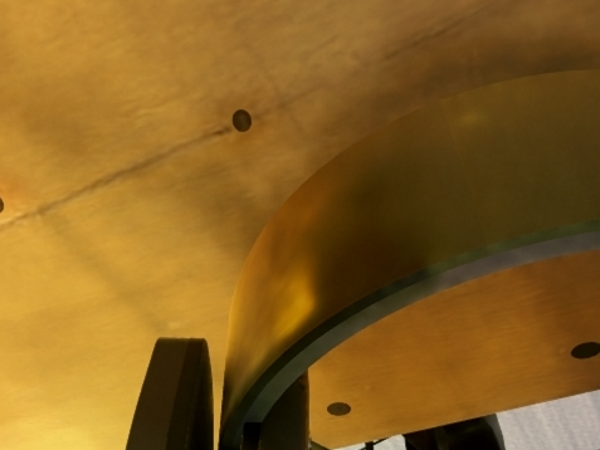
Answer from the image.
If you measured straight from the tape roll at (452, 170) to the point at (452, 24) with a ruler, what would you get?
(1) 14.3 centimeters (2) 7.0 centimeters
2
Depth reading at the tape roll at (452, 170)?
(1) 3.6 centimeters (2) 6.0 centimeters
2
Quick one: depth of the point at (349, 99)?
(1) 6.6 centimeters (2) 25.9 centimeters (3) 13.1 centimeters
3
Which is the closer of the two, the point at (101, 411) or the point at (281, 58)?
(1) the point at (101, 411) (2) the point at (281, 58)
2
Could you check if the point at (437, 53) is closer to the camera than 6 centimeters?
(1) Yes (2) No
2
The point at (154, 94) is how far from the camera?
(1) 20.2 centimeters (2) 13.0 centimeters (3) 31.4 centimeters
2
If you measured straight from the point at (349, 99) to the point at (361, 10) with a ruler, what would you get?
2.0 centimeters
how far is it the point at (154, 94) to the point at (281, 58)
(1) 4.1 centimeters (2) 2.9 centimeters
2
